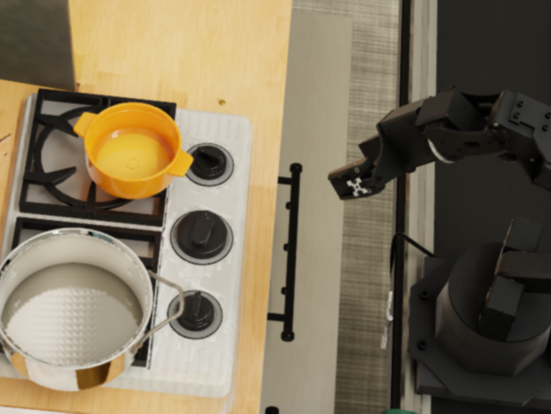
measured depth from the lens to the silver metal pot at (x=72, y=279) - 1.6 meters
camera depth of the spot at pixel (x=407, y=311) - 1.6 meters
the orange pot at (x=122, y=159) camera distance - 1.6 meters
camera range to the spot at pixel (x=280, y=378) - 1.7 meters
